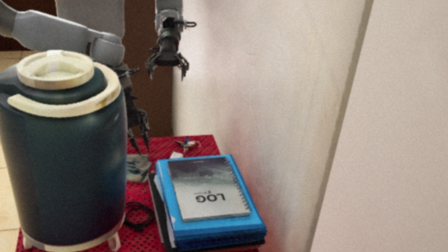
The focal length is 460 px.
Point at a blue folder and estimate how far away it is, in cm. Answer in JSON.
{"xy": [235, 232], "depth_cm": 108.2}
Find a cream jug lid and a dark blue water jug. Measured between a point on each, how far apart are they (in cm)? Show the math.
Cream jug lid: at (61, 76), depth ≈ 88.2 cm
Dark blue water jug: at (45, 156), depth ≈ 87.9 cm
Offset across the image ≈ 15.5 cm
Depth offset = 88.2 - 87.9 = 0.3 cm
Distance = √(offset across the image² + depth offset²) = √(15.5² + 0.3²) = 15.5 cm
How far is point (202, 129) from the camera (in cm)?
201.5
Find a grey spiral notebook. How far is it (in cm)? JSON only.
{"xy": [217, 185], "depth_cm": 120.8}
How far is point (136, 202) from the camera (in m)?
1.265
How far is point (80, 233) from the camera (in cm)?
100.8
